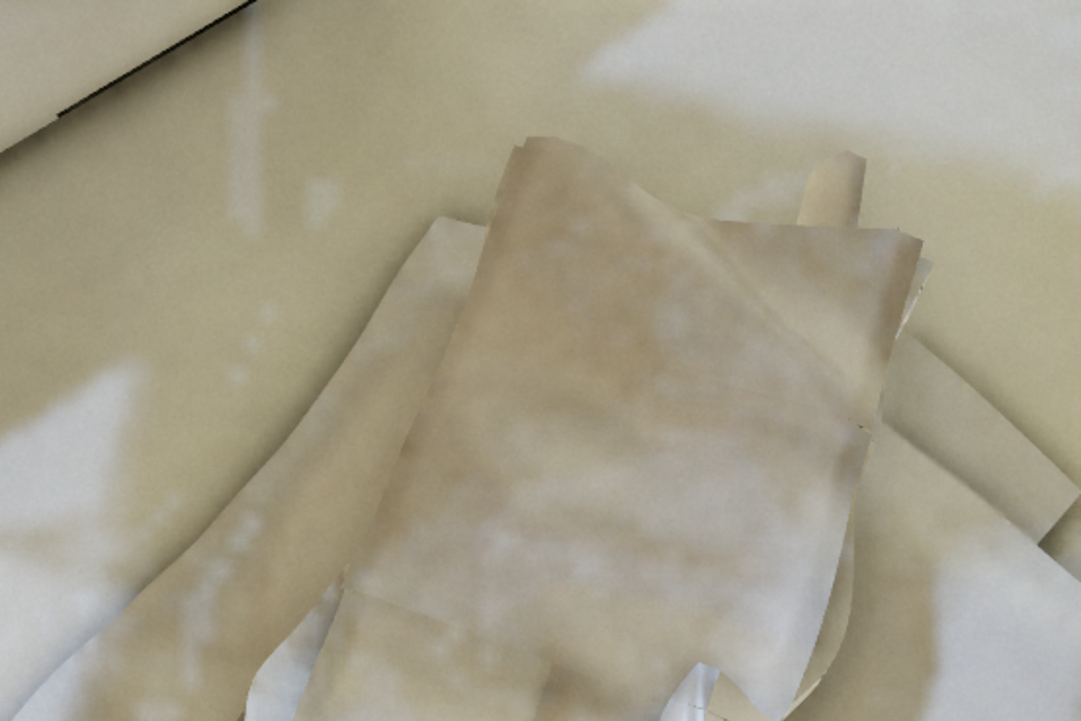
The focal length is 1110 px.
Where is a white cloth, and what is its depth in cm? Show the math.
Pixel: (683, 532)
Endpoints: (381, 496), (805, 699)
Apparent size = √((805 − 381)² + (699 − 496)²) = 470 px
True size ≈ 10.7 cm
Distance from the camera = focal length × true size / apparent size = 1110 × 10.7 / 470 = 25.3 cm
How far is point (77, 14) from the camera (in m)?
0.360
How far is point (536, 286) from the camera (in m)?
0.283
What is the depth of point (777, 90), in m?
0.378
